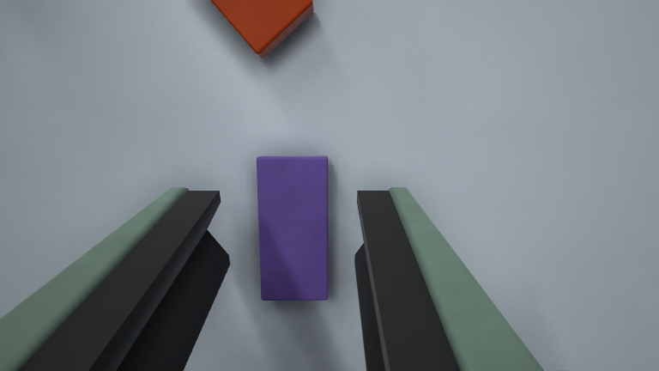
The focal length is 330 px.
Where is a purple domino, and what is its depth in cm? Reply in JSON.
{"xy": [281, 263], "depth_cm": 9.9}
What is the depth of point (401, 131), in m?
0.100
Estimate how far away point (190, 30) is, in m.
0.095
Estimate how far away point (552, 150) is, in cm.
10.2
